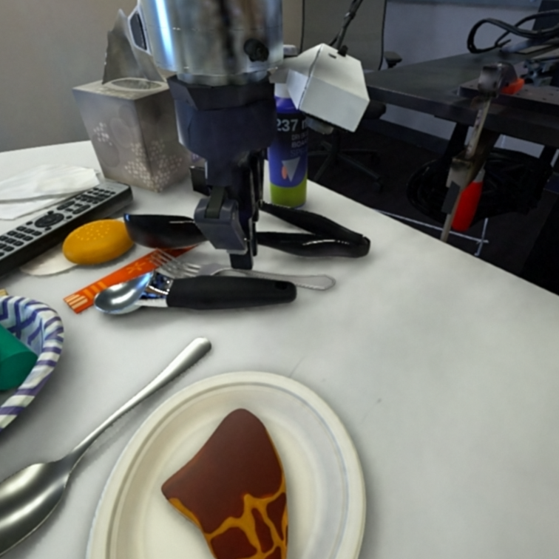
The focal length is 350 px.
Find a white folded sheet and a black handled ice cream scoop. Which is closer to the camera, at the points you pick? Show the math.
White folded sheet: pixel (46, 186), depth ~ 48.8 cm
Black handled ice cream scoop: pixel (172, 289), depth ~ 31.4 cm
Depths: 31.4 < 48.8
Answer: black handled ice cream scoop
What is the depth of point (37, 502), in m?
0.204
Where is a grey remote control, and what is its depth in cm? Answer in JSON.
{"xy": [58, 219], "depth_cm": 39.8}
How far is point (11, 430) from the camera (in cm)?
23.8
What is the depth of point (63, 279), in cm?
35.6
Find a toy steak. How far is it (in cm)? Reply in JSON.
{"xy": [248, 477], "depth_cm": 20.7}
